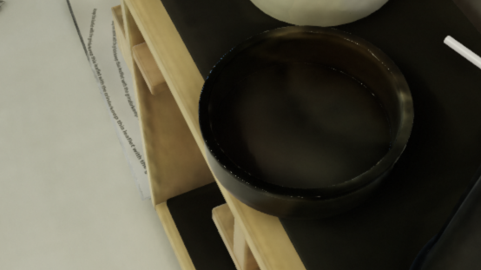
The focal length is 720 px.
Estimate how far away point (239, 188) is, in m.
0.237
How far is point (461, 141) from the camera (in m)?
0.249
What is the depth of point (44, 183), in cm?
48.5
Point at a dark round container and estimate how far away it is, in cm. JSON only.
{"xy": [330, 93], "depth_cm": 26.0}
